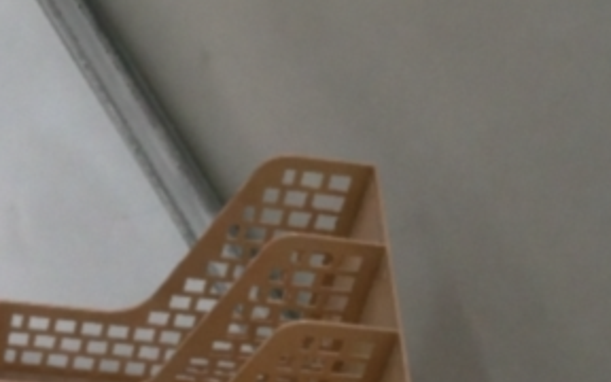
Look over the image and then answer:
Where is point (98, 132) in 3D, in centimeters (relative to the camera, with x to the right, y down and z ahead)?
(-18.9, -5.3, 179.4)

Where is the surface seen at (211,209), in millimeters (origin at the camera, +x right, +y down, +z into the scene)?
(-86, 16, 1784)

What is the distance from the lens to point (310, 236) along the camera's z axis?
4.456 feet

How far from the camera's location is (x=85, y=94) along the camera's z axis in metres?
1.827

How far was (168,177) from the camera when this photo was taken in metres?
1.791

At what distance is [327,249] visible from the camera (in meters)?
1.368

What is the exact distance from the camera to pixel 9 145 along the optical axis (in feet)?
5.756

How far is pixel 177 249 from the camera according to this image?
5.612 ft

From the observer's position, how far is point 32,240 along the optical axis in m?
1.677

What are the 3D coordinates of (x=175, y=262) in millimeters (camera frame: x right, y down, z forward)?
(-113, 62, 1699)

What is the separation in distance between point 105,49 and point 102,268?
1.000ft

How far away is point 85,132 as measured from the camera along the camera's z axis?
1790mm

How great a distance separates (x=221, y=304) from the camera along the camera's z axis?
55.07 inches
